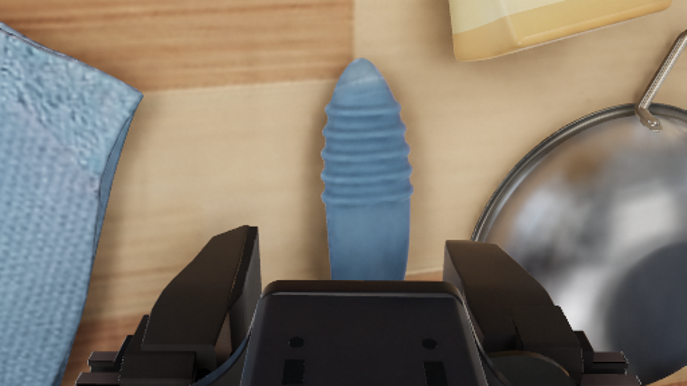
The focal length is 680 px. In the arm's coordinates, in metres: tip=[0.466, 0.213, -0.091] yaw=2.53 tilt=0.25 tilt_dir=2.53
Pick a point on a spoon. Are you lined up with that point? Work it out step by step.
Spoon: pixel (353, 140)
Spot straight below the gripper: (348, 265)
Offset right in the picture: about 0.002 m
Offset up in the picture: about 0.032 m
Picture right, in the arm's axes = (cos(yaw), sin(yaw)) = (cos(2.53), sin(2.53)) = (-0.819, 0.574)
Picture up, in the arm's axes = (-sin(yaw), cos(yaw)) = (-0.574, -0.819)
Move = offset right * picture right + offset up * picture up = 0.002 * (-0.819, 0.574) + 0.032 * (-0.574, -0.819) = (-0.020, -0.025) m
New position = tip + move = (0.466, 0.213) + (-0.020, -0.025) = (0.446, 0.188) m
Length of the move = sqrt((-0.020)^2 + (-0.025)^2) = 0.032 m
Lined up (within 0.02 m)? 0.032 >= 0.02, so no
